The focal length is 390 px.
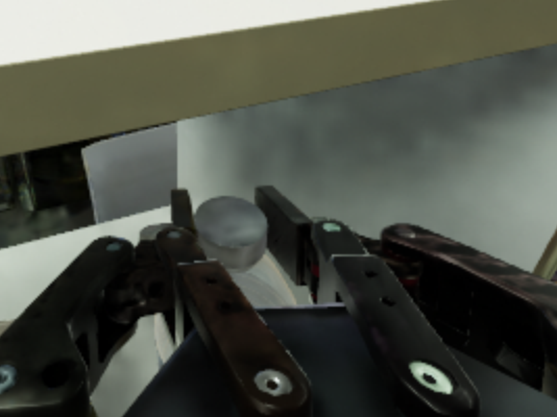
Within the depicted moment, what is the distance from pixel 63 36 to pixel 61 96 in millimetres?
11

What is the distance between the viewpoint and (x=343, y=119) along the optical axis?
205 mm

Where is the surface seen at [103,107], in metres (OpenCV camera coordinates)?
(-0.024, -0.014, 0.047)

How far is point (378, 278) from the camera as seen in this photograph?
0.107 metres

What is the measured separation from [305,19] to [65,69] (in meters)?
0.036

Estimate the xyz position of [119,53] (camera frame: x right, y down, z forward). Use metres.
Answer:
(-0.020, -0.020, 0.044)

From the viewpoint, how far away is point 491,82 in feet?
0.490

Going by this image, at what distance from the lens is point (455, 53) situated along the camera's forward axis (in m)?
0.082

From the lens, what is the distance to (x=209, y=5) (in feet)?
0.210

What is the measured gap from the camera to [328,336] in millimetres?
98

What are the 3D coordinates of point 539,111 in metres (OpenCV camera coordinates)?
(0.069, -0.034, 0.144)

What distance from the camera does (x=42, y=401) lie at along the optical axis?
67 millimetres

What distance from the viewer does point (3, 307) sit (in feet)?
1.052

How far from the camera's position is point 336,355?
0.306 feet

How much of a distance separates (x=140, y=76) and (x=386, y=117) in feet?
0.497

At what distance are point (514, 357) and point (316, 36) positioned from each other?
99mm
